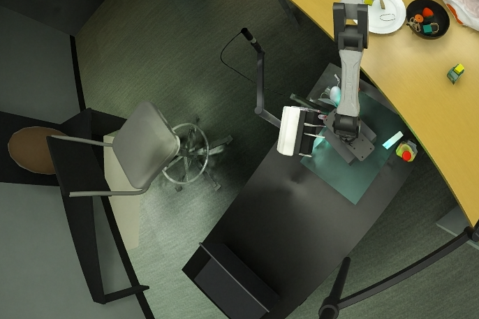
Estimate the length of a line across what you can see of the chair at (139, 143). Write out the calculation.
Actual size ≈ 56.1 cm
Edges: (137, 105), (142, 193)
Apparent size = √((142 - 137)² + (193 - 105)²) = 88 px
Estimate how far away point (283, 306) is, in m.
1.050
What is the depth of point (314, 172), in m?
1.059
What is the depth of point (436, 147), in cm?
74.3
